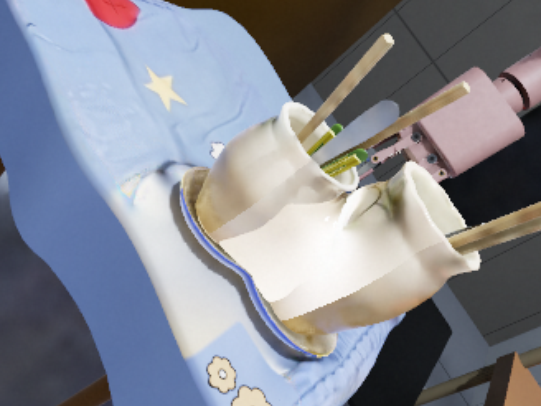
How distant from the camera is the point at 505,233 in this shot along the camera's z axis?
301 millimetres

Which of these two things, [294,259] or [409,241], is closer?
[409,241]

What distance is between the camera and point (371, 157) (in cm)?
53.5

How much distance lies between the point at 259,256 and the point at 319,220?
2.28 inches

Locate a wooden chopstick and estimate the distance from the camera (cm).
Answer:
(383, 40), 25.3 cm

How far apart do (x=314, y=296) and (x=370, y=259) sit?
0.181ft

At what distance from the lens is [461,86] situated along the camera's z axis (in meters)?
0.275

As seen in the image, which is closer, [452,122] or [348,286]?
[348,286]

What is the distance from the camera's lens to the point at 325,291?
13.99 inches

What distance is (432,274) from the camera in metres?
0.334

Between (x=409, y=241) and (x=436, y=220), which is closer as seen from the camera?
(x=409, y=241)

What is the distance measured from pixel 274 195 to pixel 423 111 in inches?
4.30

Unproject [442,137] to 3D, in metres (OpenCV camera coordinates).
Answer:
(0.179, -0.067, 0.522)

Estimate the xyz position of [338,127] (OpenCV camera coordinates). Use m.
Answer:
(0.043, -0.047, 0.314)

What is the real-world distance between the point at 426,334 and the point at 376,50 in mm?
1006

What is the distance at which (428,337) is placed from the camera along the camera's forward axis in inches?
44.68

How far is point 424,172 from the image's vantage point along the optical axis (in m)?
0.375

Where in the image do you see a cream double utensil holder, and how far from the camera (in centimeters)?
(277, 205), 34.2 centimeters

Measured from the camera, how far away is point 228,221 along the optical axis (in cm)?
36.4
